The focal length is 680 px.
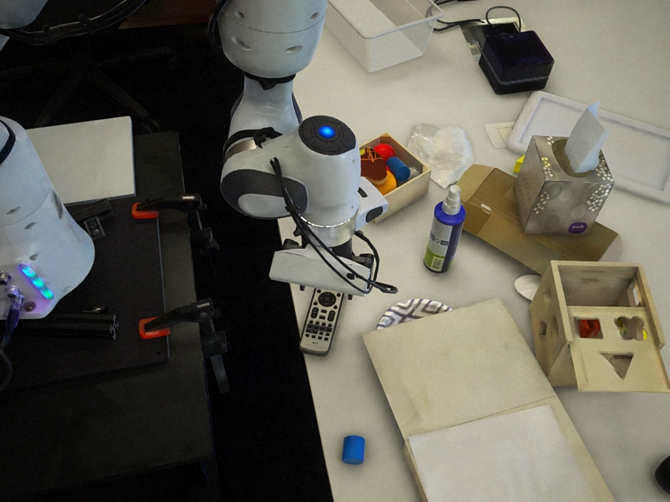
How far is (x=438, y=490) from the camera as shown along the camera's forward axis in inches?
35.99

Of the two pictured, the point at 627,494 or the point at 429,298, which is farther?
the point at 429,298

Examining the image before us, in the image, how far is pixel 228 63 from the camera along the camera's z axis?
2.740m

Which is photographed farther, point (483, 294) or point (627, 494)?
point (483, 294)

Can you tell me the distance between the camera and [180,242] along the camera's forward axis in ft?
3.396

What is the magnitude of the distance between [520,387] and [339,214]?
0.387m

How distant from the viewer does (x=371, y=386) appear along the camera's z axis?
1.052 m

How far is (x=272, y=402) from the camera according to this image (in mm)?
1843

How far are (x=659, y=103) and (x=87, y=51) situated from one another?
200.2 cm

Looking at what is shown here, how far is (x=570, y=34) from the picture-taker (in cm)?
161.8

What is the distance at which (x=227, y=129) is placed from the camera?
2502mm

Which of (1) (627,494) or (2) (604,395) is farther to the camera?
(2) (604,395)

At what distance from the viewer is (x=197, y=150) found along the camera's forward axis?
2434 mm

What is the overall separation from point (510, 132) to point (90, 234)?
33.65 inches

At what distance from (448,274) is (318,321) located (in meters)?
0.253

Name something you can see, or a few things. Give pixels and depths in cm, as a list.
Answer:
- chair (76, 73): 245.9 cm
- black box (528, 65): 143.3 cm

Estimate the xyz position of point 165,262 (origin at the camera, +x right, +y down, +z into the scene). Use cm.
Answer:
(-25.2, 1.7, 101.2)

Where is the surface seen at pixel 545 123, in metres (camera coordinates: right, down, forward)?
(0.438, -0.266, 1.417)
